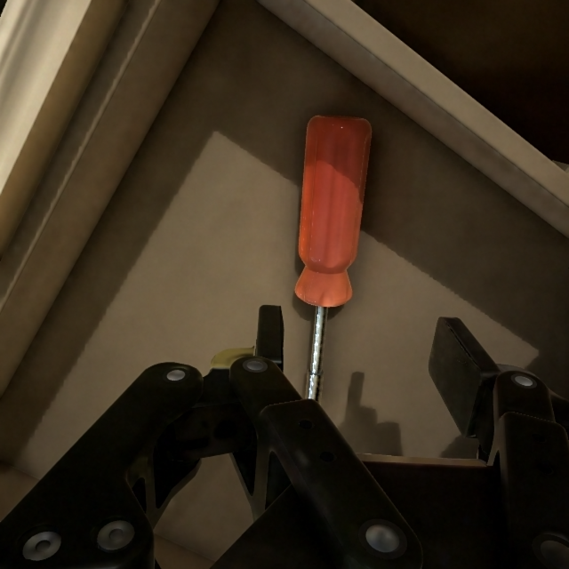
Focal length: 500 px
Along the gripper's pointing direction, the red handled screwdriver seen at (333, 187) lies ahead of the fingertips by 7.7 cm.
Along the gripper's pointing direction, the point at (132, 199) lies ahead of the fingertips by 10.6 cm.
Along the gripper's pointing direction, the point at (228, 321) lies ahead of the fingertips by 10.7 cm.
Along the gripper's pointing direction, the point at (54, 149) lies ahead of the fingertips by 1.9 cm.
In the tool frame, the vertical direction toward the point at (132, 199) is up.
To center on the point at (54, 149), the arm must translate left.
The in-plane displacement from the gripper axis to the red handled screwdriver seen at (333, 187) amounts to 0.2 cm to the left and 3.6 cm up.
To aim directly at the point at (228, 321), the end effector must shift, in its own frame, down.
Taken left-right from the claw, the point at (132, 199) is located 10.4 cm to the left.
